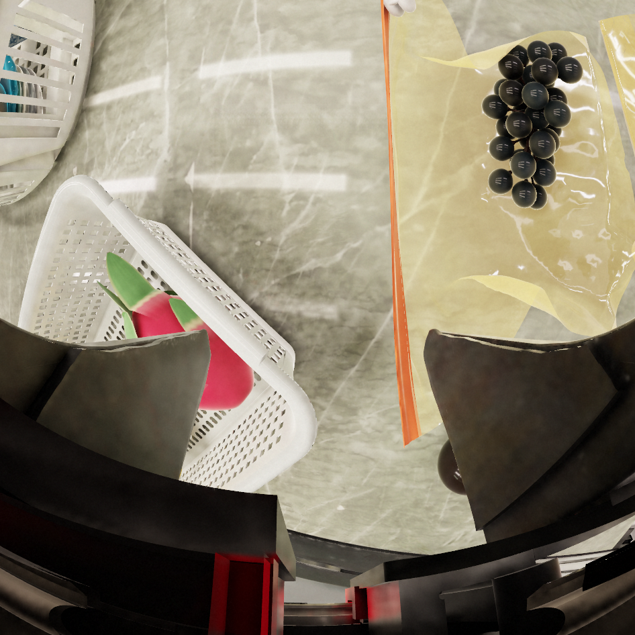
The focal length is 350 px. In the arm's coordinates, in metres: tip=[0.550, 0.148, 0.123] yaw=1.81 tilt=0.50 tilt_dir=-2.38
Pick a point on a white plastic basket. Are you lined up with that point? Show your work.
White plastic basket: pixel (212, 304)
Spot straight below the gripper: (367, 255)
Offset right in the picture ≈ -0.076 m
Offset up in the picture ≈ -0.015 m
Picture right, in the arm's axes = (cos(yaw), sin(yaw)) = (cos(1.81), sin(1.81)) = (-0.237, 0.972)
Picture up, in the arm's axes = (-sin(yaw), cos(yaw)) = (-0.972, -0.237)
Move = offset right × picture right + offset up × picture up = -0.076 × (-0.237, 0.972) + (-0.015) × (-0.972, -0.237) = (0.033, -0.070) m
Target = tip + move = (0.550, 0.148) + (0.033, -0.070) = (0.583, 0.078) m
Distance to move = √(0.033² + (-0.070)²) = 0.077 m
Lined up (within 0.02 m)? 0.077 ≥ 0.02, so no
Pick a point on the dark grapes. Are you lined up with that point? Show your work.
Dark grapes: pixel (529, 91)
Spot straight below the gripper: (367, 255)
Offset right in the picture ≈ 0.111 m
Offset up in the picture ≈ 0.122 m
Picture right, in the arm's axes = (cos(yaw), sin(yaw)) = (cos(1.81), sin(1.81)) = (-0.237, 0.972)
Picture up, in the arm's axes = (-sin(yaw), cos(yaw)) = (-0.972, -0.237)
Move = offset right × picture right + offset up × picture up = 0.111 × (-0.237, 0.972) + 0.122 × (-0.972, -0.237) = (-0.145, 0.079) m
Target = tip + move = (0.550, 0.148) + (-0.145, 0.079) = (0.405, 0.227) m
Distance to move = √((-0.145)² + 0.079²) = 0.165 m
Lined up (within 0.02 m)? 0.165 ≥ 0.02, so no
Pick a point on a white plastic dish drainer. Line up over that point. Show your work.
White plastic dish drainer: pixel (31, 148)
Spot straight below the gripper: (367, 255)
Offset right in the picture ≈ -0.337 m
Offset up in the picture ≈ 0.120 m
Picture right, in the arm's axes = (cos(yaw), sin(yaw)) = (cos(1.81), sin(1.81)) = (-0.237, 0.972)
Picture up, in the arm's axes = (-sin(yaw), cos(yaw)) = (-0.972, -0.237)
Move = offset right × picture right + offset up × picture up = -0.337 × (-0.237, 0.972) + 0.120 × (-0.972, -0.237) = (-0.037, -0.356) m
Target = tip + move = (0.550, 0.148) + (-0.037, -0.356) = (0.513, -0.208) m
Distance to move = √((-0.037)² + (-0.356)²) = 0.358 m
Lined up already (within 0.02 m)? 0.358 ≥ 0.02, so no
